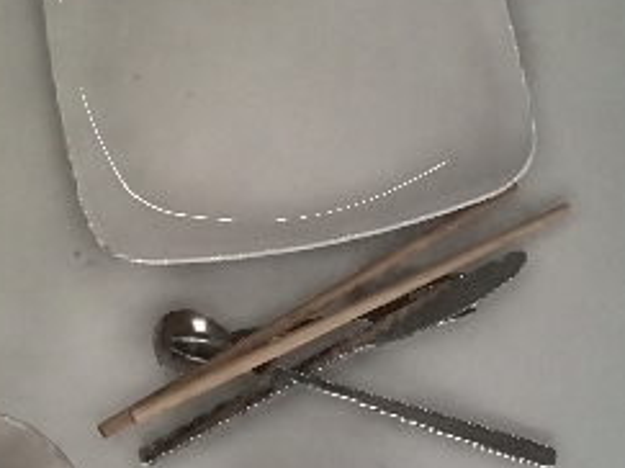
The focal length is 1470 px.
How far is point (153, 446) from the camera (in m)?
0.711
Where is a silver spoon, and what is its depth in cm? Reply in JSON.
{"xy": [538, 451], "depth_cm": 69.6}
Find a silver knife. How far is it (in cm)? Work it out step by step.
Pixel: (435, 309)
Edge pixels: (306, 375), (527, 260)
Apparent size = √((527 − 306)² + (375 − 260)²) = 249 px
Actual size ≈ 12.1 cm
Depth = focal length × actual size / apparent size = 1470 × 12.1 / 249 = 71.4 cm
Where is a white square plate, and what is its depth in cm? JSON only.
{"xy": [181, 32], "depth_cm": 77.9}
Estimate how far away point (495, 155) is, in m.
0.732
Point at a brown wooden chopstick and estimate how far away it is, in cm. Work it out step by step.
Pixel: (273, 348)
Edge pixels: (131, 418), (569, 205)
Apparent size = √((569 − 131)² + (418 − 205)²) = 487 px
Actual size ≈ 24.1 cm
Depth = focal length × actual size / apparent size = 1470 × 24.1 / 487 = 72.7 cm
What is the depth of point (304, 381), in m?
0.706
